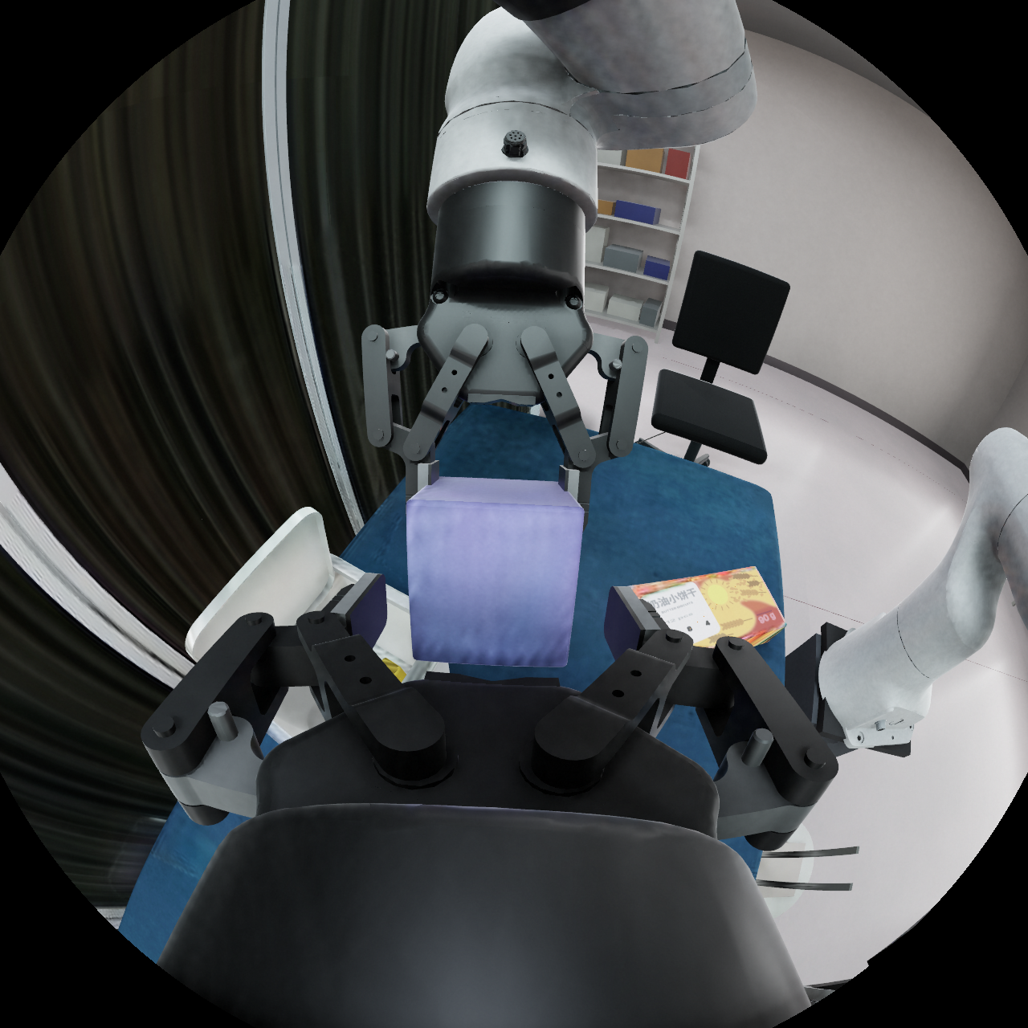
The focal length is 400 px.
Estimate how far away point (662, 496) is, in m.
0.601
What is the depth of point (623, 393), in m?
0.175
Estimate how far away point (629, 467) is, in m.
0.643
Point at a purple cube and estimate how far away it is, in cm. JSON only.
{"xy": [476, 552], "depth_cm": 15.3}
